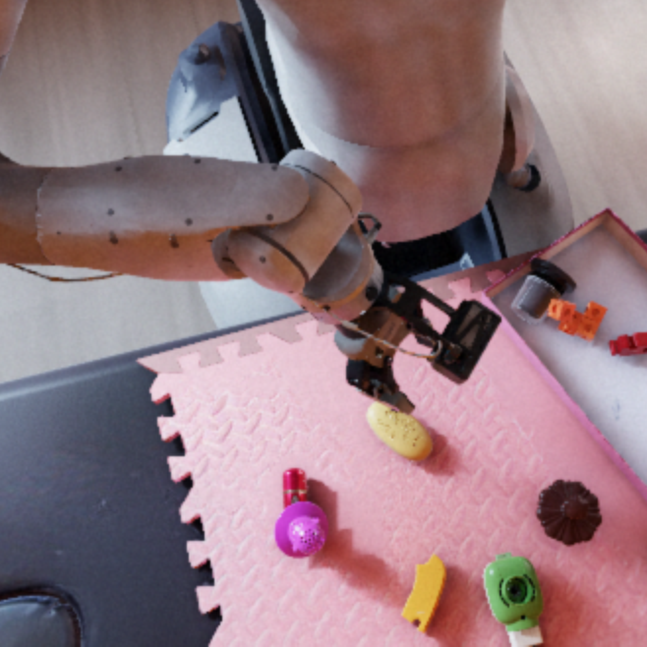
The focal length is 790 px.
To fit around the brown head massager at (561, 518), the fingers should spread 6.4 cm.
Measured from the camera, the brown head massager at (561, 518) is 79.9 cm away.
